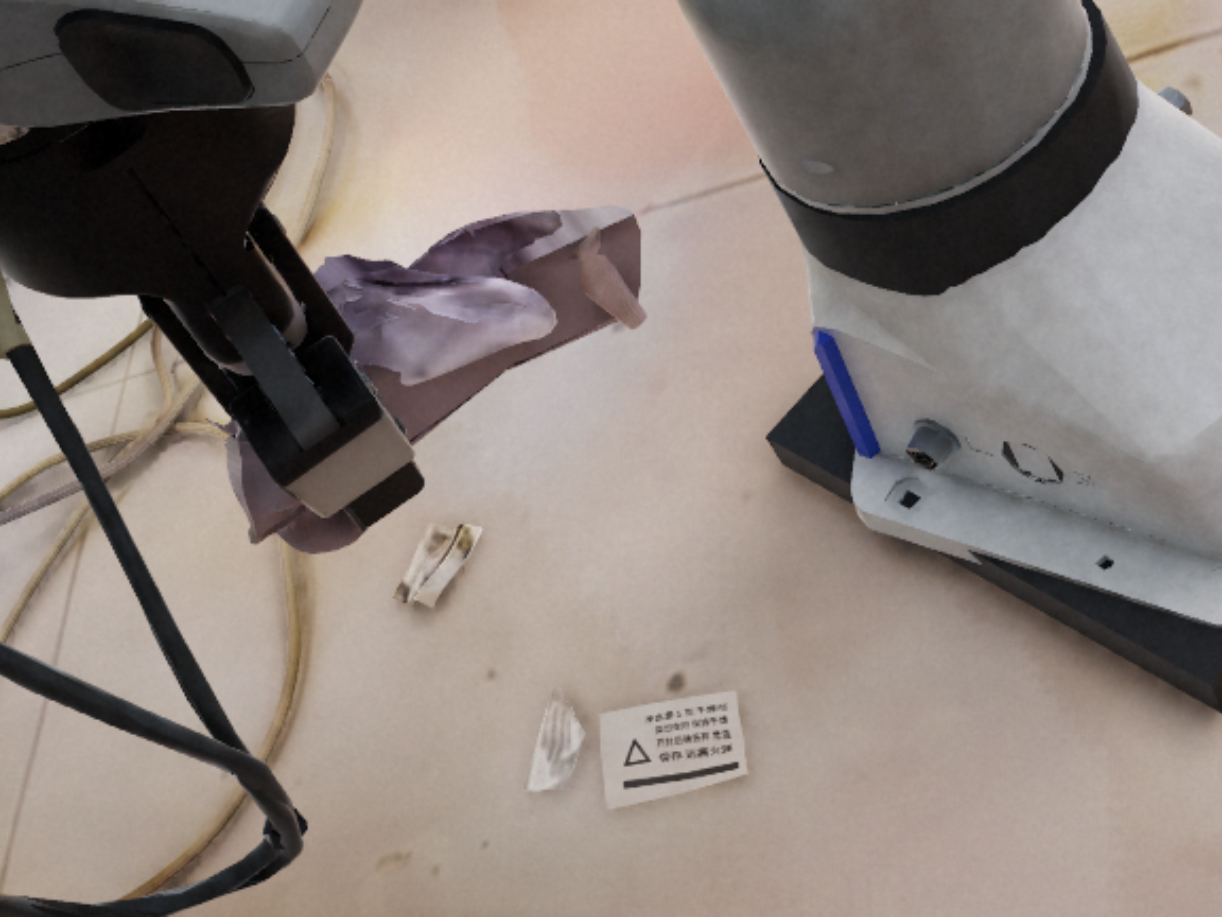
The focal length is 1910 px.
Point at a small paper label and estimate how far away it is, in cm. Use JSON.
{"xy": [633, 737], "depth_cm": 70.4}
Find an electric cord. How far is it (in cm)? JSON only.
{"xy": [289, 673], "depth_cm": 80.9}
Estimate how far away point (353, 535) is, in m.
0.50
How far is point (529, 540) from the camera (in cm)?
79.5
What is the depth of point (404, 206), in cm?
97.3
